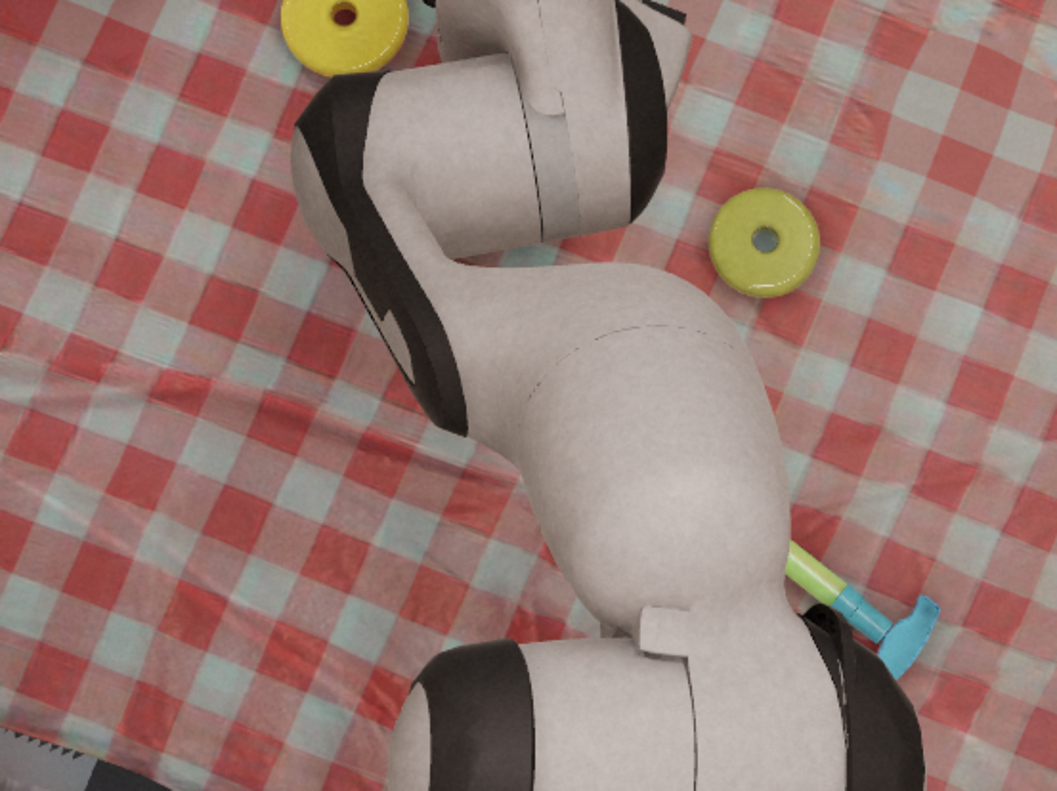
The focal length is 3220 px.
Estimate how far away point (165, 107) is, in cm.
192.6
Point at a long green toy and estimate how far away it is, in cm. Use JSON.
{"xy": [897, 652], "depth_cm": 185.7}
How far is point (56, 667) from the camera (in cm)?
183.6
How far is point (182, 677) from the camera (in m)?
1.840
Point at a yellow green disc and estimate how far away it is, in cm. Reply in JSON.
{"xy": [805, 235], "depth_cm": 192.0}
